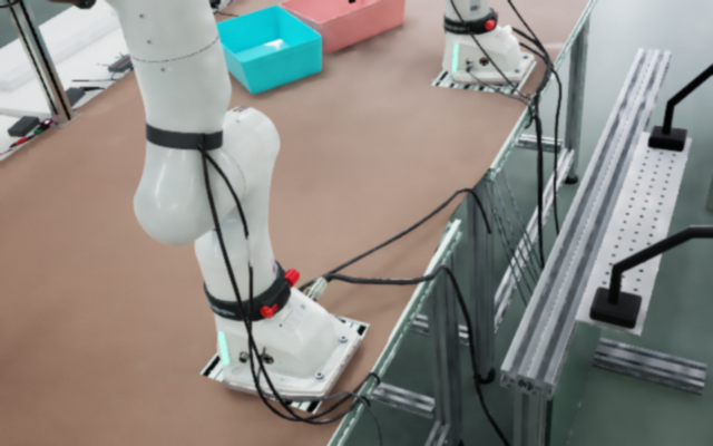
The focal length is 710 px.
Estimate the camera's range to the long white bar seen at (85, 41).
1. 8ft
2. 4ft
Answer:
1
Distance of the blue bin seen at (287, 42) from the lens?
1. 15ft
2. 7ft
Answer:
2
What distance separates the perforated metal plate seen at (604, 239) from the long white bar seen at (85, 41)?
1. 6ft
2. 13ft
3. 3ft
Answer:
1
